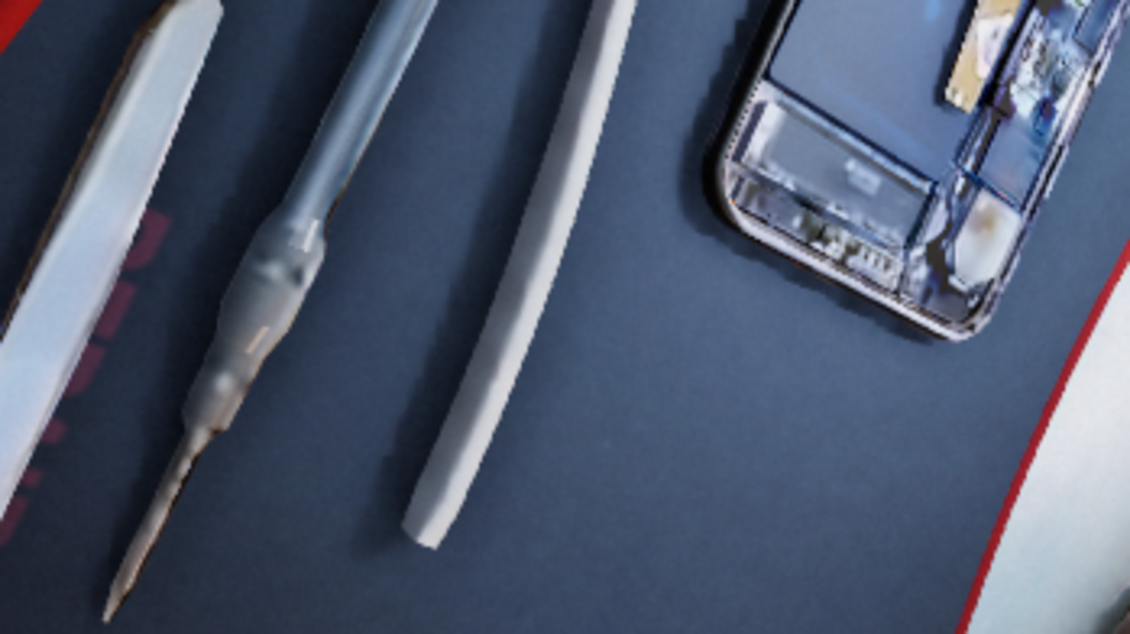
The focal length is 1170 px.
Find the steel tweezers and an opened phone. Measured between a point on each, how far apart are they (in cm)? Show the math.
Steel tweezers: at (85, 266), depth ≈ 15.3 cm
Opened phone: at (875, 14), depth ≈ 20.5 cm
Offset in the image plane ≈ 12.5 cm
Depth offset = 20.5 - 15.3 = 5.2 cm
Straight-line distance = √(offset in the image plane² + depth offset²) = √(12.5² + 5.2²) = 13.5 cm
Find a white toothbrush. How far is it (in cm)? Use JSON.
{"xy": [616, 17], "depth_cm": 17.6}
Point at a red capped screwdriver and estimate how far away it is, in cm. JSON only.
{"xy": [289, 250], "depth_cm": 16.0}
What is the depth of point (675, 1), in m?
0.191
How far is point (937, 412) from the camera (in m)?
0.245
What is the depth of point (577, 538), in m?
0.208
